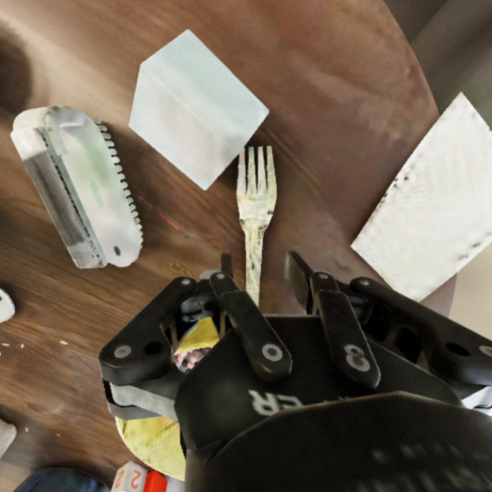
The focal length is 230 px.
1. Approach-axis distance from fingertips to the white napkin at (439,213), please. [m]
0.025
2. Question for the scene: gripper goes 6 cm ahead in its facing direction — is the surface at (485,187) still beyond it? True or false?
false
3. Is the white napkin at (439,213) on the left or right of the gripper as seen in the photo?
right
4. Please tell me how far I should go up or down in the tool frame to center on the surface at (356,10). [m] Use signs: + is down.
-0.156
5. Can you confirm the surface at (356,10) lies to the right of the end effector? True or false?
true
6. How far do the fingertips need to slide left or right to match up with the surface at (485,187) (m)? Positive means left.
-0.177
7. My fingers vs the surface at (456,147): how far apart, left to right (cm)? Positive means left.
-14.3
